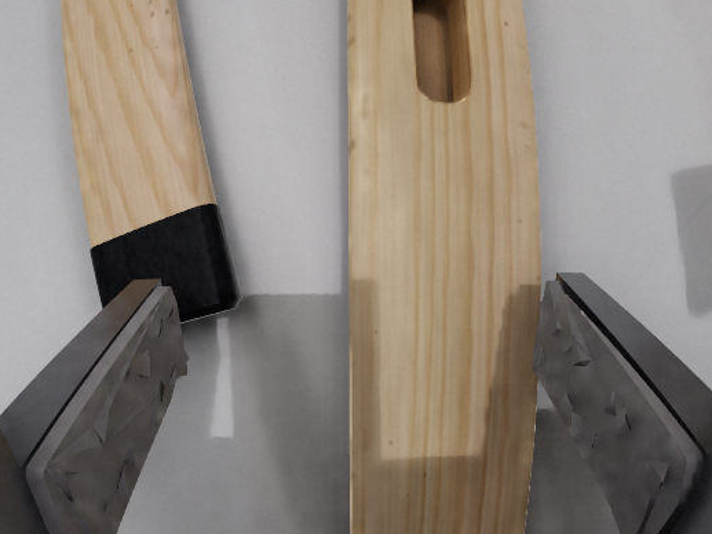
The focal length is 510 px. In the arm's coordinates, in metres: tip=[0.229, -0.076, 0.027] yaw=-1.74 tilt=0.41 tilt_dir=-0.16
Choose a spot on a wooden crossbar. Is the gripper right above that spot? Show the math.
Wooden crossbar: pixel (127, 131)
Going straight down, the gripper lands at: (359, 320)
Gap right in the picture ~ -0.047 m
Gap up in the picture ~ 0.040 m
Picture right, in the arm's axes = (cos(yaw), sin(yaw)) = (cos(-1.74), sin(-1.74)) = (-0.168, -0.986)
Picture up, in the arm's axes = (-sin(yaw), cos(yaw)) = (0.986, -0.168)
Move = gap right * picture right + gap up * picture up = -0.047 * (-0.168, -0.986) + 0.040 * (0.986, -0.168) = (0.047, 0.040) m
Target = tip + move = (0.229, -0.076) + (0.047, 0.040) = (0.276, -0.036) m
Length of the move = sqrt(0.047**2 + 0.040**2) = 0.062 m
Lined up (within 0.02 m)? 0.062 >= 0.02, so no
